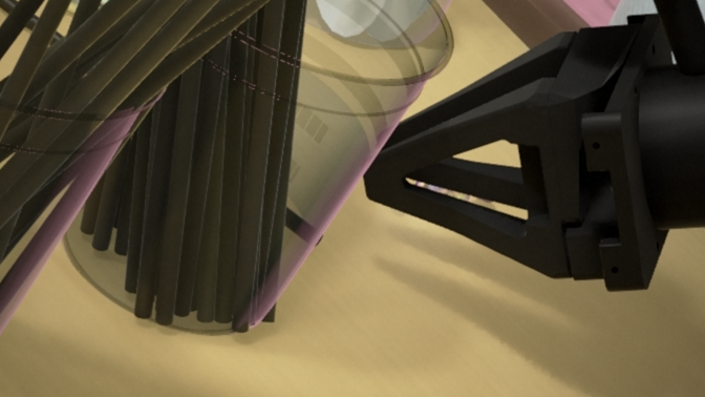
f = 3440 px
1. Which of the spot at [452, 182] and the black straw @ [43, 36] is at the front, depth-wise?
The black straw @ [43, 36]
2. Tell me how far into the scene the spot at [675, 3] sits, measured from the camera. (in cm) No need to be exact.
115 cm
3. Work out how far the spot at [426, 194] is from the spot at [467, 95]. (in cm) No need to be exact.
4 cm
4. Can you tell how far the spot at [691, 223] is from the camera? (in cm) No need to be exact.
117 cm
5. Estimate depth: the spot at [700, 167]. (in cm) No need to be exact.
115 cm
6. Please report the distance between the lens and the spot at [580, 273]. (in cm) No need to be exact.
117 cm
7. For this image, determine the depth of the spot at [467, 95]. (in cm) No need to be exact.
121 cm
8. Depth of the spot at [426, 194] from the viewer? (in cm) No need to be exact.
119 cm
